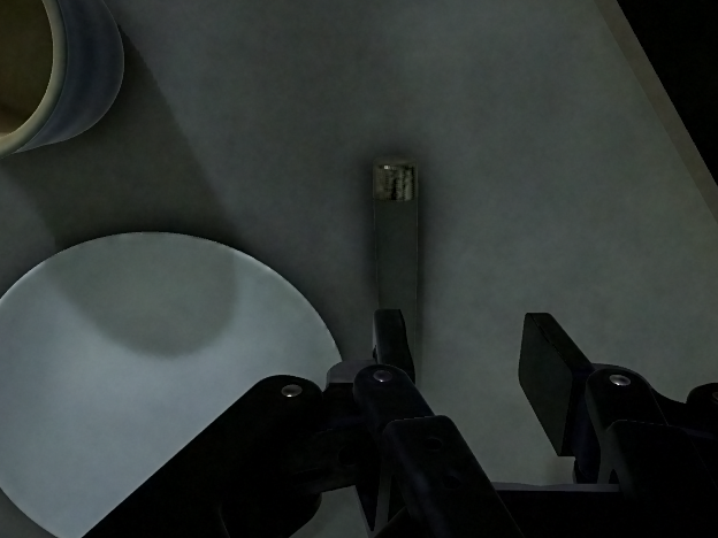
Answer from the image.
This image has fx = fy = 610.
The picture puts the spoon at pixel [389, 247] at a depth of 22 centimeters.
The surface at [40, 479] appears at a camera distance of 24 centimeters.
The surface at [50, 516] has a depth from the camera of 24 centimeters.
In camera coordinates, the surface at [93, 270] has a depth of 22 centimeters.
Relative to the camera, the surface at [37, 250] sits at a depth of 22 centimeters.
